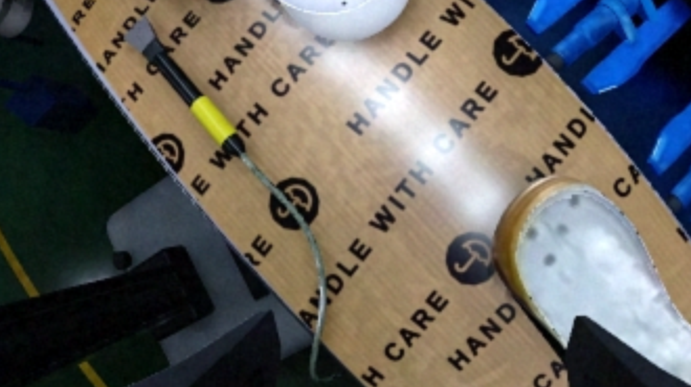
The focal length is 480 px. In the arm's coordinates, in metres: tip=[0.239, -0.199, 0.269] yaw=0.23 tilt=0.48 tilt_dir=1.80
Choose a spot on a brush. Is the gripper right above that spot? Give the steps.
Brush: pixel (170, 70)
Spot straight below the gripper: (425, 255)
Gap right in the image ≈ -0.172 m
Gap up in the image ≈ 0.125 m
Image right, in the arm's axes = (cos(yaw), sin(yaw)) = (cos(0.23), sin(0.23)) = (0.974, 0.228)
Image up, in the arm's axes = (-sin(yaw), cos(yaw)) = (-0.228, 0.974)
Move = gap right × image right + gap up × image up = -0.172 × (0.974, 0.228) + 0.125 × (-0.228, 0.974) = (-0.196, 0.083) m
Target = tip + move = (0.239, -0.199) + (-0.196, 0.083) = (0.043, -0.116) m
Length of the move = √((-0.196)² + 0.083²) = 0.213 m
Lined up (within 0.02 m)? 0.213 ≥ 0.02, so no
